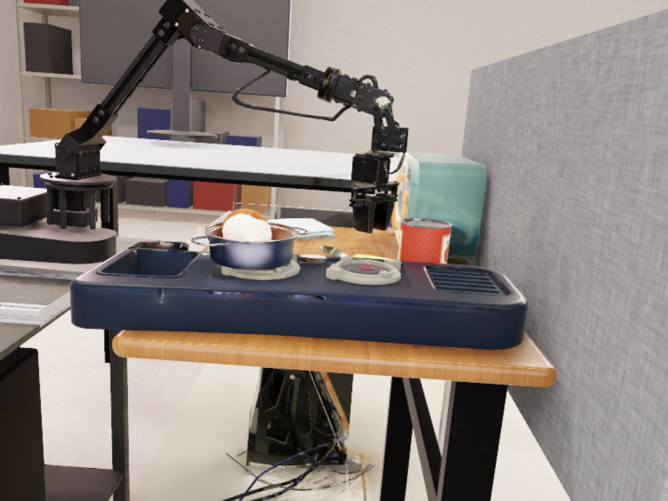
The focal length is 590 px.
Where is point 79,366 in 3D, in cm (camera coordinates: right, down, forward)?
(-85.2, 38.9, 196.1)

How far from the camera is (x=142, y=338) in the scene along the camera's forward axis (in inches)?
21.10

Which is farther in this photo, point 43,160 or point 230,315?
point 43,160

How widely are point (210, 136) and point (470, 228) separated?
103.3cm

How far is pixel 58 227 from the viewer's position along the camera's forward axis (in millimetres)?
879

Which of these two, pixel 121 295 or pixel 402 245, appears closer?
pixel 121 295

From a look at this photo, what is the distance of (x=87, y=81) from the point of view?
1702 millimetres

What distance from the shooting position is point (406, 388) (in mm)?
1016

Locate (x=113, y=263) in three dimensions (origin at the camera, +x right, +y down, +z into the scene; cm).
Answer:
(-22.9, 1.4, 60.8)

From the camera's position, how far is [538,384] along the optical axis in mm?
534

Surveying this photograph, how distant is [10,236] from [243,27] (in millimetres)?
1063

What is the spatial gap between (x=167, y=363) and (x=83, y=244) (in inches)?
51.34

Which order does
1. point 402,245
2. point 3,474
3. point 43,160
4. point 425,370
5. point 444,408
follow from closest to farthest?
1. point 425,370
2. point 402,245
3. point 3,474
4. point 444,408
5. point 43,160

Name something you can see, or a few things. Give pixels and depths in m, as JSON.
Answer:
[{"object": "pot", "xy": [248, 259], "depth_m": 0.586}, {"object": "dark blue toy stove", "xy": [372, 285], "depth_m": 0.606}]

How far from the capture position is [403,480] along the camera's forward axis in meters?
1.17

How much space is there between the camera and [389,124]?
2.480 feet

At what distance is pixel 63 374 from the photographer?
1.90 meters

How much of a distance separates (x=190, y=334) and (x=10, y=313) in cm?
24.3
